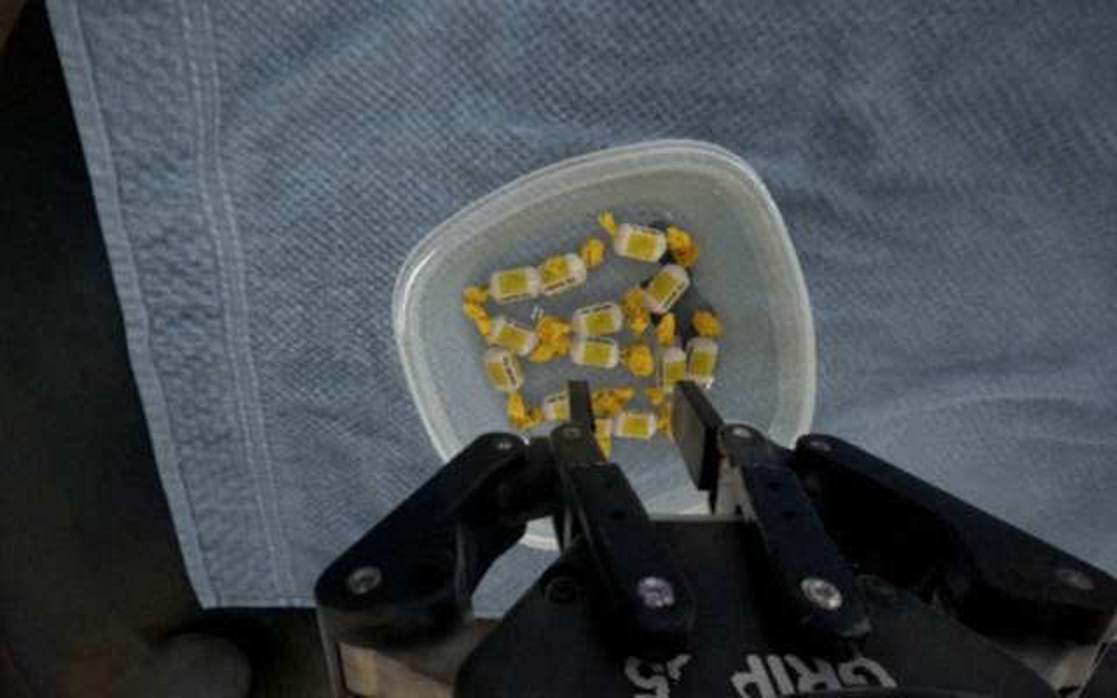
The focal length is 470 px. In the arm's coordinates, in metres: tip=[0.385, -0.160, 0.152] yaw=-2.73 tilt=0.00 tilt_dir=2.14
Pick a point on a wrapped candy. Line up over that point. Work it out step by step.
Wrapped candy: pixel (590, 348)
Where the gripper would land: (602, 335)
Gap right in the image: about -0.007 m
Gap up in the image: about -0.003 m
Image right, in the arm's axes = (cos(yaw), sin(yaw)) = (cos(-2.73), sin(-2.73)) = (-0.916, -0.400)
Image up, in the arm's axes = (-sin(yaw), cos(yaw)) = (0.400, -0.916)
Move = gap right * image right + gap up * image up = -0.007 * (-0.916, -0.400) + (-0.003) * (0.400, -0.916) = (0.005, 0.006) m
New position = tip + move = (0.385, -0.160) + (0.005, 0.006) = (0.390, -0.154) m
Distance to move = sqrt(0.005^2 + 0.006^2) = 0.008 m
Lined up before the move (within 0.02 m)? 0.008 < 0.02, so yes
